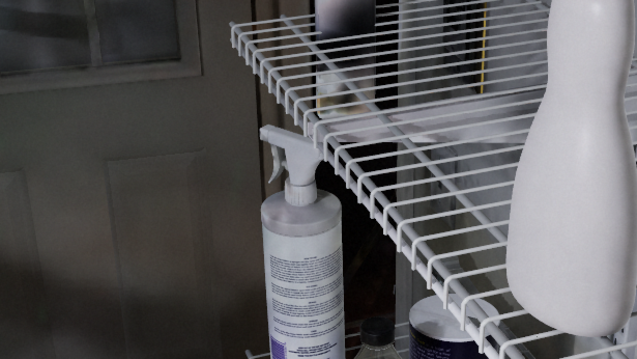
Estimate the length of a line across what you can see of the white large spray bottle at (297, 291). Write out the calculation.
Physical span: about 8.0 cm
Endpoints: (266, 292), (343, 290)
Span in the image = sqrt((343 - 266)^2 + (292 - 290)^2) = 77 px
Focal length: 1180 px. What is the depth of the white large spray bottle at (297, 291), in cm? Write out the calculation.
Depth = focal length * physical span / span in the image = 1180 * 8.0 / 77 = 122.6 cm
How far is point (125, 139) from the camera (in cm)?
238.3
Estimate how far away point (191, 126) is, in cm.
240.2
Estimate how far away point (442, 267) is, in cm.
72.0
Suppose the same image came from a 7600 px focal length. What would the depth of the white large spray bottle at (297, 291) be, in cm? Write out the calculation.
Depth = focal length * physical span / span in the image = 7600 * 8.0 / 77 = 789.6 cm
